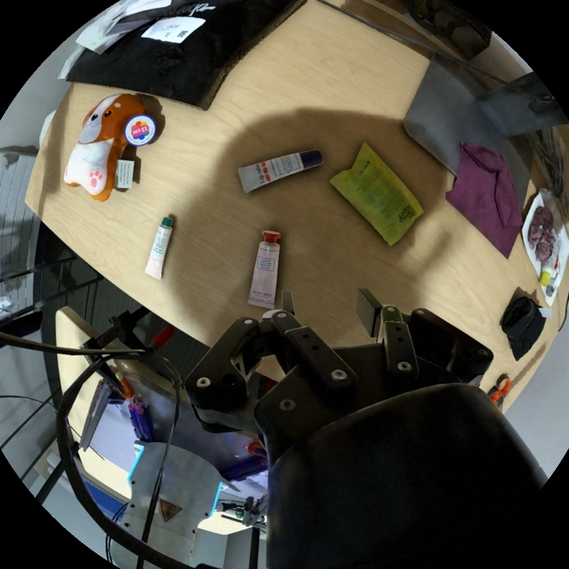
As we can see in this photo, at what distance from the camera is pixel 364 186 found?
19.6 centimetres

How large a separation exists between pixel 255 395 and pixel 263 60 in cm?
138.6

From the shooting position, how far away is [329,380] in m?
0.069

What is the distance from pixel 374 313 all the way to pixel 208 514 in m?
0.394

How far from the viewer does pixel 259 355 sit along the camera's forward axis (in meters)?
0.119

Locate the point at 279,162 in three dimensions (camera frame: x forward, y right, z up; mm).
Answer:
(193, -5, 115)

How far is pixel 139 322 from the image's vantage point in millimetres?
1092

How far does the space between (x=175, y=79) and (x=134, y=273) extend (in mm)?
240

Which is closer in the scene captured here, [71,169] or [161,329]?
[71,169]

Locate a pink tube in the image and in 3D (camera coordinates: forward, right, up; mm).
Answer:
[265, 258], at (216, -18, 25)

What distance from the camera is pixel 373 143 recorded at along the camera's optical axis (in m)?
0.199

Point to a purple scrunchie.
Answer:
[535,236]

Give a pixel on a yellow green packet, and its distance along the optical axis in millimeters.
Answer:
(394, 216), 204 millimeters

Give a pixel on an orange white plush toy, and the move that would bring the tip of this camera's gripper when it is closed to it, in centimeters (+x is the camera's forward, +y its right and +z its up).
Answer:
(103, 174), offset (-0.8, -22.0, 12.8)

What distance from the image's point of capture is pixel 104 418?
0.303 meters

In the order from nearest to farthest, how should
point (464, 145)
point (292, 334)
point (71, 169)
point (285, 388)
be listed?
point (285, 388) → point (292, 334) → point (71, 169) → point (464, 145)

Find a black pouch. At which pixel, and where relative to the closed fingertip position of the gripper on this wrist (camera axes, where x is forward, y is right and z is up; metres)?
[524,325], offset (0.049, 0.371, -0.056)

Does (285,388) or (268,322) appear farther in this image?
(268,322)

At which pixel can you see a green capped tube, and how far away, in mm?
[158,251], 219 mm

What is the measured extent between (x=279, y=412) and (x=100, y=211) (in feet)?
1.028

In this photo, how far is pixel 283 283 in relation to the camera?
24.1 cm

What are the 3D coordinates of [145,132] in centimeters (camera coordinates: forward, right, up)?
(17.5, -15.2, 16.6)

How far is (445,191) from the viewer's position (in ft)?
0.687
